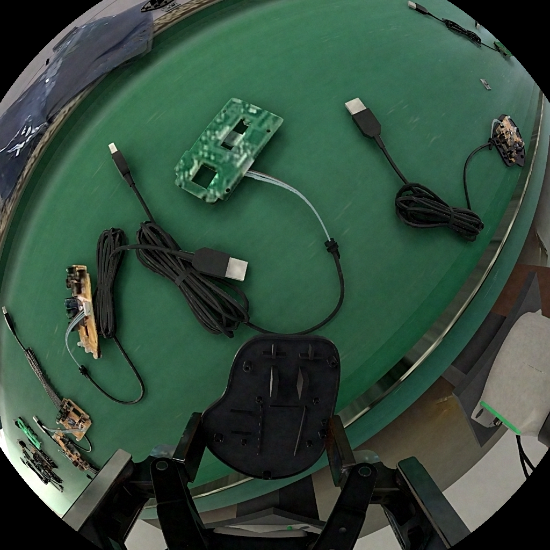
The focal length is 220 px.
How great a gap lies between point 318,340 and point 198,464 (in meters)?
0.09

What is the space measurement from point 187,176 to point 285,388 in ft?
0.45

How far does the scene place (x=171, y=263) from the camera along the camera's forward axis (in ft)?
0.43

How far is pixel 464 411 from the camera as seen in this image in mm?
162

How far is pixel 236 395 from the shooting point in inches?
3.77

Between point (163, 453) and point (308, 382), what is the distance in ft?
0.25

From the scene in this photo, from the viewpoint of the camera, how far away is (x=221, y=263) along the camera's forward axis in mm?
134

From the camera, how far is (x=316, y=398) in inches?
3.81

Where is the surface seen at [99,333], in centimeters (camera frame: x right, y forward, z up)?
(-14.5, 14.0, -4.8)

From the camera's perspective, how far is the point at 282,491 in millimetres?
260

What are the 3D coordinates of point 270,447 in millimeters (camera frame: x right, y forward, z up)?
(-3, 102, -99)

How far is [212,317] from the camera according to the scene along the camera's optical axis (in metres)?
0.13

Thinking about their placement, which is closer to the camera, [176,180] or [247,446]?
[247,446]

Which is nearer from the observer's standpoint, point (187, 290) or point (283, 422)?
point (283, 422)

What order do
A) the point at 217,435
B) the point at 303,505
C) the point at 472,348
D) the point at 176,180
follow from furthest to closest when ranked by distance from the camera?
the point at 303,505
the point at 472,348
the point at 176,180
the point at 217,435

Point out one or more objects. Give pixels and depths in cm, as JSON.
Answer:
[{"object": "green circuit board", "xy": [219, 162], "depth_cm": 12.7}, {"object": "tan circuit board", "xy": [77, 292], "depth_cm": 12.7}]

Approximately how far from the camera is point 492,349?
153 mm

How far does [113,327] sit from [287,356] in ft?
0.47
